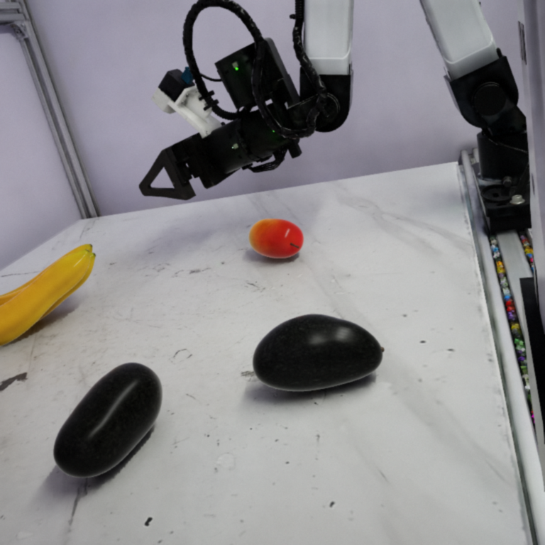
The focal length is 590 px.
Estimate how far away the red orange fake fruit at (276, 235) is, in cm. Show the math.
Actual size ≈ 4.6 cm
Edge pixels: (276, 218), (276, 258)
Size in pixels = 258 − 218 = 40 px
Depth = focal length × actual size ÷ size in pixels = 590 × 4.6 ÷ 40 = 67.8 cm
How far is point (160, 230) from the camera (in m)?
0.945
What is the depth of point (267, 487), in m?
0.353
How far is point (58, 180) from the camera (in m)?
1.140
